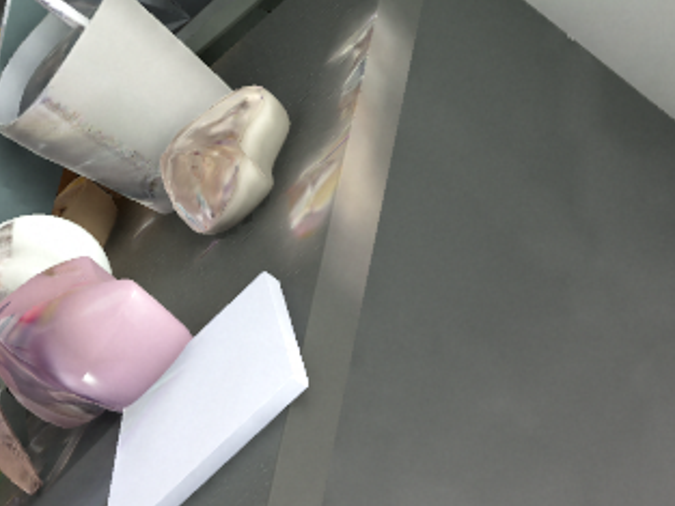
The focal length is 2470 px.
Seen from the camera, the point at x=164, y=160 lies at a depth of 1202 mm.
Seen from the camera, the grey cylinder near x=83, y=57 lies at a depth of 1196 mm.
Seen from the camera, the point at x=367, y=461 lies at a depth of 1018 mm.
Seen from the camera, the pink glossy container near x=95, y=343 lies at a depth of 1100 mm.
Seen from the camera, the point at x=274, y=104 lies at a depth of 1184 mm.
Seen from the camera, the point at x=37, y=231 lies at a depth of 1225 mm.
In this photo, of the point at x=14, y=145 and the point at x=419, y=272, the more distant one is the point at x=14, y=145.
